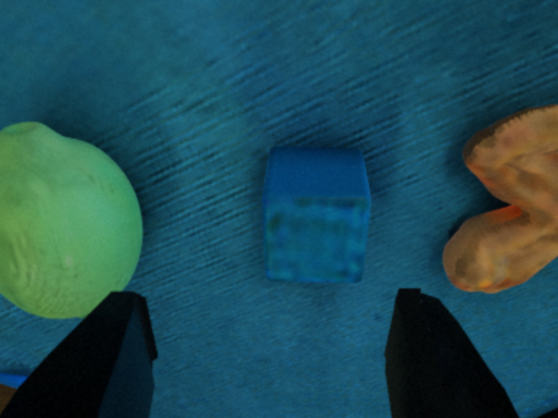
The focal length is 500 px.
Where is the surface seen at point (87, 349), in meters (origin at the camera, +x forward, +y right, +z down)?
(0.091, -0.034, 0.025)

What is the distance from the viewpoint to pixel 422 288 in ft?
0.593

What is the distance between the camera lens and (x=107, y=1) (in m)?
0.133

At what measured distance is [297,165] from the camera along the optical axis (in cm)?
14.0

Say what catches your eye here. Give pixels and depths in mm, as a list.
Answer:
- chicken wing (500, 252): 150 mm
- green lime (35, 197): 123 mm
- blue block (333, 239): 134 mm

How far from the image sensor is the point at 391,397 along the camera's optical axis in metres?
0.106

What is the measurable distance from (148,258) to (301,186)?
0.248 feet

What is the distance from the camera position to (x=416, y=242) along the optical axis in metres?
0.169

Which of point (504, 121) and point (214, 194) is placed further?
point (214, 194)

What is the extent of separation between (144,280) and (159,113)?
0.067m

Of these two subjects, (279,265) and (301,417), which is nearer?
(279,265)

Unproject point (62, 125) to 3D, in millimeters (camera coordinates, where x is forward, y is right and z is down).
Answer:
(153, -65, -25)

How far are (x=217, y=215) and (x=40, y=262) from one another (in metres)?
0.057

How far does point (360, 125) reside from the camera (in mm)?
147

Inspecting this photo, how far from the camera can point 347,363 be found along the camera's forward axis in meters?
0.205

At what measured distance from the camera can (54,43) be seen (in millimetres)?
140

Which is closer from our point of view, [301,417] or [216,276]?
[216,276]
